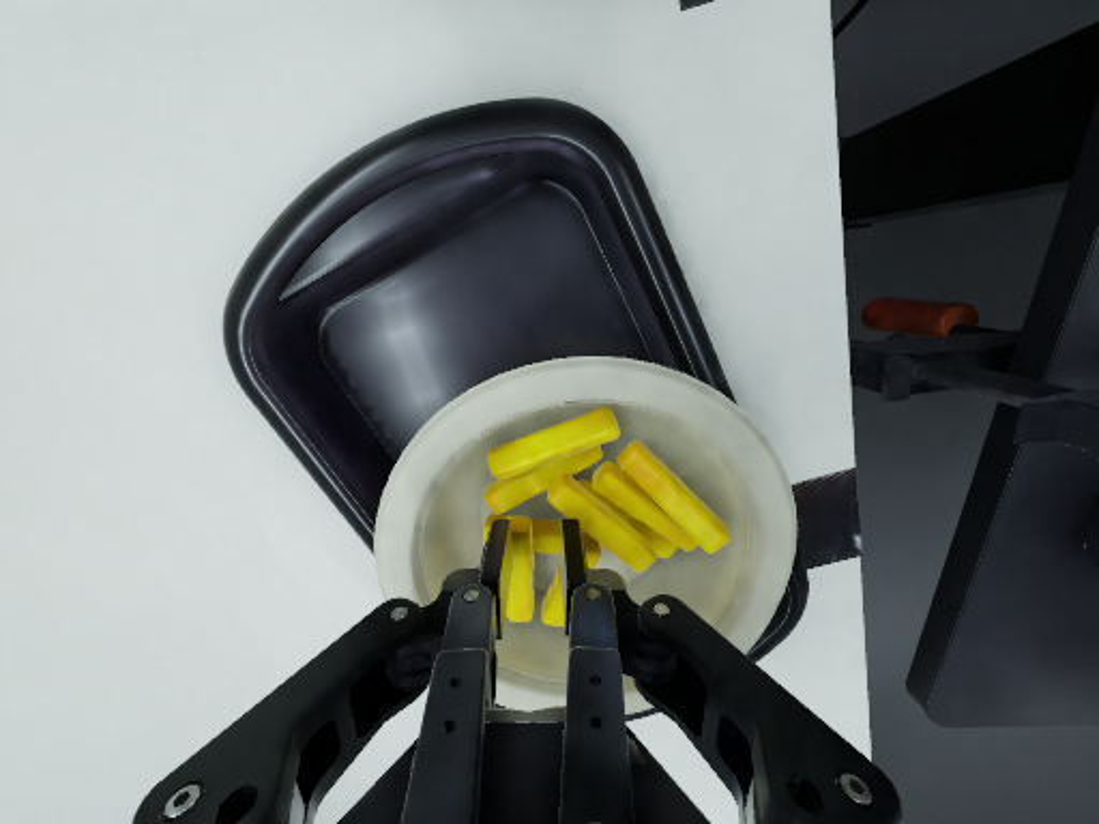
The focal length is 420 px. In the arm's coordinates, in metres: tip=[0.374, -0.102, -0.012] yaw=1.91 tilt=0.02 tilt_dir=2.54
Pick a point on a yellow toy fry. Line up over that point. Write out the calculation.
Yellow toy fry: at (511, 486)
Where the gripper would land: (538, 503)
Gap right in the image ≈ -0.010 m
Gap up in the image ≈ 0.015 m
Image right, in the arm's axes = (cos(yaw), sin(yaw)) = (cos(1.91), sin(1.91)) = (-0.333, 0.943)
Image up, in the arm's axes = (-sin(yaw), cos(yaw)) = (-0.943, -0.333)
Move = gap right × image right + gap up × image up = -0.010 × (-0.333, 0.943) + 0.015 × (-0.943, -0.333) = (-0.011, -0.014) m
New position = tip + move = (0.374, -0.102) + (-0.011, -0.014) = (0.363, -0.116) m
Length of the move = √((-0.011)² + (-0.014)²) = 0.018 m
Lined up before the move (within 0.02 m)? 0.018 < 0.02, so yes
